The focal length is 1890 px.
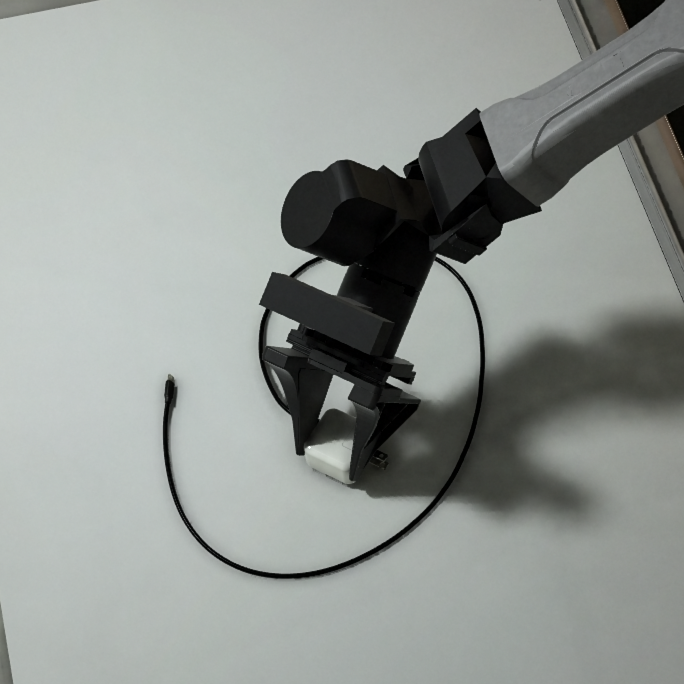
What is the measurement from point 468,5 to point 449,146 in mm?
426

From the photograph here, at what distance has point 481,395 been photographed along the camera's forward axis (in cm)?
149.8

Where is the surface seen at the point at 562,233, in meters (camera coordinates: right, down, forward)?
(0.185, -0.091, 1.585)

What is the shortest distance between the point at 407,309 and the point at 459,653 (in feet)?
0.83

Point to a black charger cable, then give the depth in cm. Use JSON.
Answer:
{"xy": [169, 398], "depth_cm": 149.9}

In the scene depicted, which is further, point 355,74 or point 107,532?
point 355,74

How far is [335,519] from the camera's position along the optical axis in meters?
1.44

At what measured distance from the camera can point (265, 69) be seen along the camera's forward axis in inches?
66.82

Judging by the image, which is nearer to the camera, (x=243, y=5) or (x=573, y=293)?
(x=573, y=293)

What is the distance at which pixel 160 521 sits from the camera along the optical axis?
144.5 centimetres

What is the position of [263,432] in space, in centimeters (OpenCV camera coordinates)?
(-6.2, 7.1, 148.8)

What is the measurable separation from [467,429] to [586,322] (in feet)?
0.46

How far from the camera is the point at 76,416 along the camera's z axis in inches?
59.03

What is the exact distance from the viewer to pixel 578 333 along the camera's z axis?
152.9 centimetres

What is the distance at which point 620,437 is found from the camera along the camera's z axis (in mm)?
1474

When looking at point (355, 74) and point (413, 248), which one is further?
point (355, 74)

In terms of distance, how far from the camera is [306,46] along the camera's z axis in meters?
1.71

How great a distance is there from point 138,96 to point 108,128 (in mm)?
44
